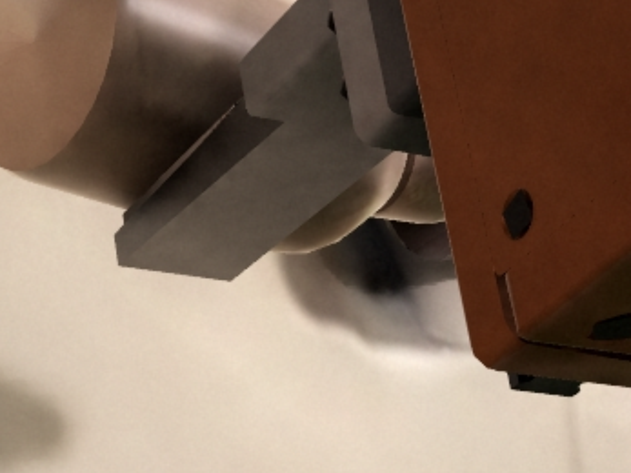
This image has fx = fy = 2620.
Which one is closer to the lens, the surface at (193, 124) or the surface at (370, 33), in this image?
The surface at (370, 33).
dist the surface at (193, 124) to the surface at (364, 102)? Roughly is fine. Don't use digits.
Six centimetres.
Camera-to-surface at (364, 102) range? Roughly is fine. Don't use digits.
Twenty-six centimetres.
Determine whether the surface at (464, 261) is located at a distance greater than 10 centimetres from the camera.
Yes.
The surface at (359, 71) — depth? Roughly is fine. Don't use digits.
Twenty-six centimetres.
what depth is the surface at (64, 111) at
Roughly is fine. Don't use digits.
Thirty-one centimetres.
